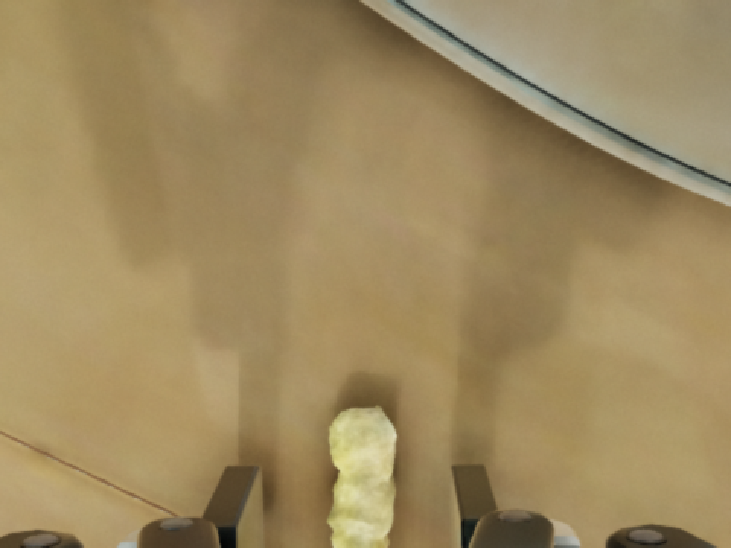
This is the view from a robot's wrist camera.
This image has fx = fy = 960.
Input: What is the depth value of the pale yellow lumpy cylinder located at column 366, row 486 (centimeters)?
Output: Approximately 18.9 cm.
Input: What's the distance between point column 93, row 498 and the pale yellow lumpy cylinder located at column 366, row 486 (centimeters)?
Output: Close to 5.7 cm.
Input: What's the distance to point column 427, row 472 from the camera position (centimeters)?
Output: 19.7 cm.
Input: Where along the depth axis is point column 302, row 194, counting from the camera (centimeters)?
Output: It's 19.3 cm away.
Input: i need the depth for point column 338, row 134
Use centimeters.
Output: Looks like 19.2 cm.
